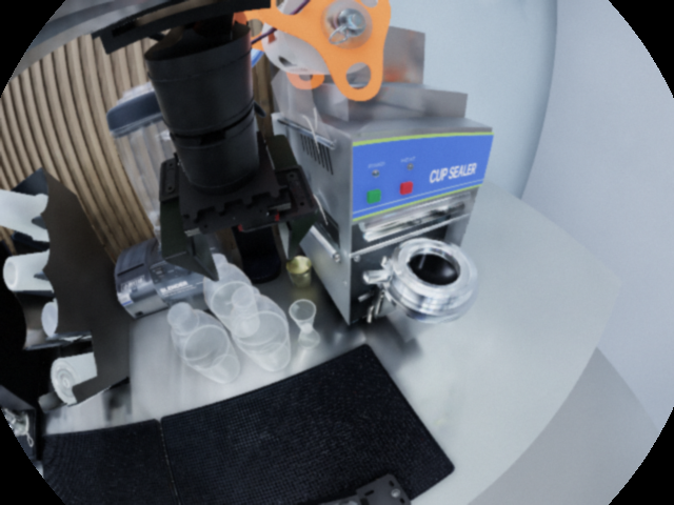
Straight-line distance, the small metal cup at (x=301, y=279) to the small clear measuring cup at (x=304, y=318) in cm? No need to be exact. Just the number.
12
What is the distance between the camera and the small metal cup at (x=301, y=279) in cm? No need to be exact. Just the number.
57
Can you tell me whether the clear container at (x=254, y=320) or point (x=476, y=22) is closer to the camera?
clear container at (x=254, y=320)
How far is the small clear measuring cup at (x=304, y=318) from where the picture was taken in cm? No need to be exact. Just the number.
46
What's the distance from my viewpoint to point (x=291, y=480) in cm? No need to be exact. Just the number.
28
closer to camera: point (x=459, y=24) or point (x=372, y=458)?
point (x=372, y=458)
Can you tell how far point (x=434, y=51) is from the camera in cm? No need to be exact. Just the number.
62
